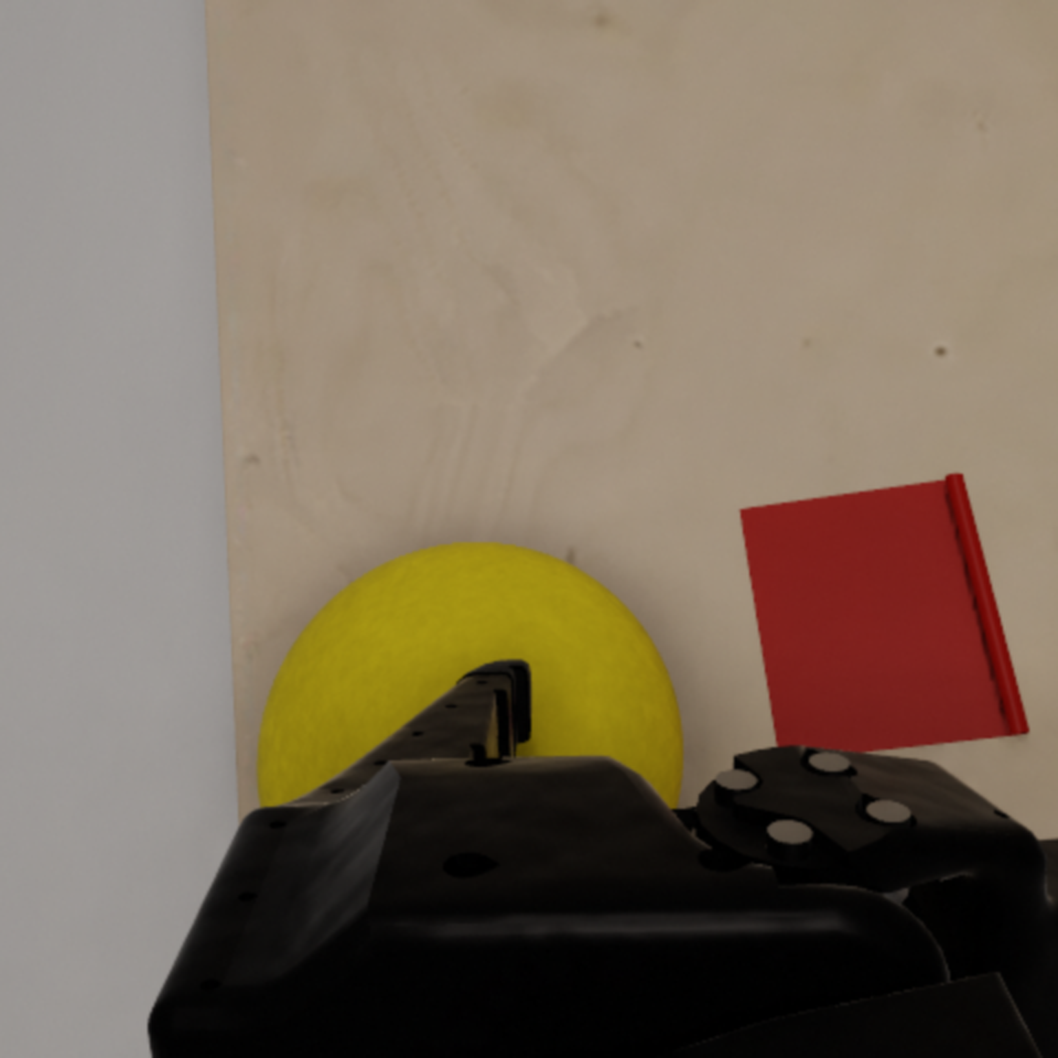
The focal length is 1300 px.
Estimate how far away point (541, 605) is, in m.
0.226
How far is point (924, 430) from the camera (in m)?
0.252
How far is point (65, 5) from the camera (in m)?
0.323
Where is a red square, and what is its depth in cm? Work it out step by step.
Position in the image: (845, 605)
Opposite edges: (862, 492), (904, 747)
Size in the image = √((904 - 862)² + (747 - 492)²) = 258 px
Real size ≈ 4.9 cm
Distance from the camera = focal length × real size / size in the image = 1300 × 4.9 / 258 = 24.7 cm
